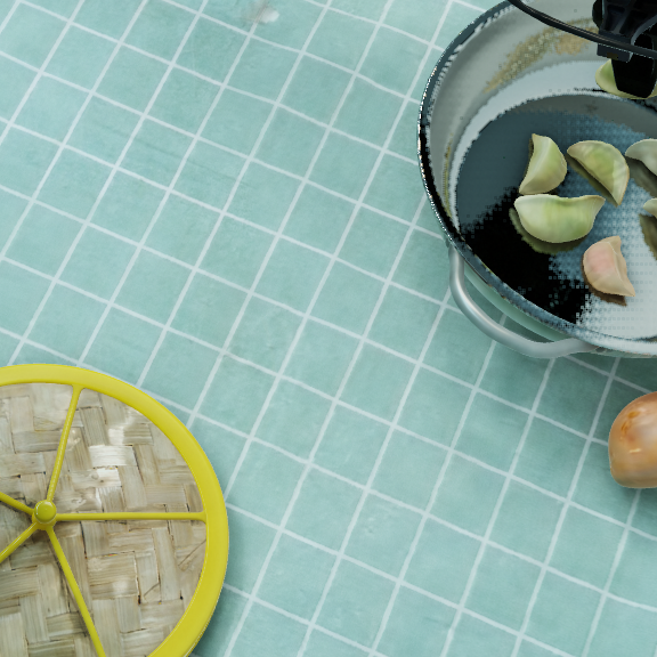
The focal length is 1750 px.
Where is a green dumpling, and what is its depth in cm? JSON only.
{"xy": [562, 219], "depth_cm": 114.8}
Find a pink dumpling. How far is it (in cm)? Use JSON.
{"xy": [607, 266], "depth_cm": 114.3}
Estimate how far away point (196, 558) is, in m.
1.030
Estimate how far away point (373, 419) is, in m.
1.100
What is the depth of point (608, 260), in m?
1.144
